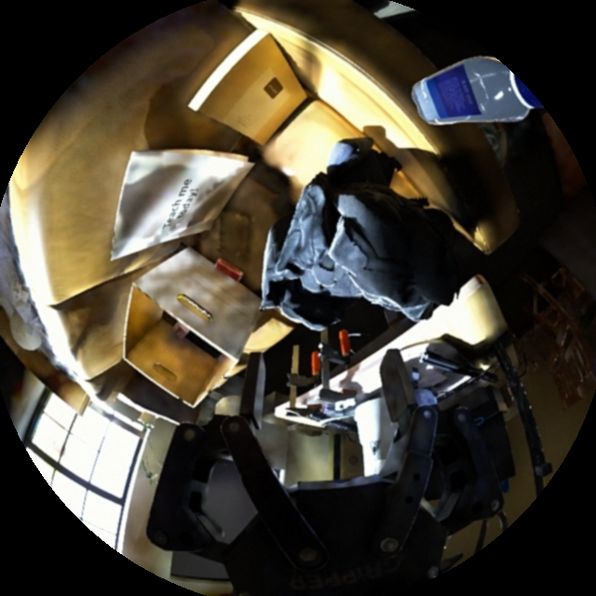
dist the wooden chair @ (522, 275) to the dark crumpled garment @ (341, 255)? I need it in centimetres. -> About 172.6 centimetres
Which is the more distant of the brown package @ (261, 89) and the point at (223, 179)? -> The point at (223, 179)
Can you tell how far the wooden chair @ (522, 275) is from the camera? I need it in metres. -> About 0.926 metres
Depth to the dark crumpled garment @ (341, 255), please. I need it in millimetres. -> About 222 millimetres
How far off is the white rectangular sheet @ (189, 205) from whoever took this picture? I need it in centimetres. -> About 38.1 centimetres
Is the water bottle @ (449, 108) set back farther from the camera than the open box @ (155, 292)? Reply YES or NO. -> NO
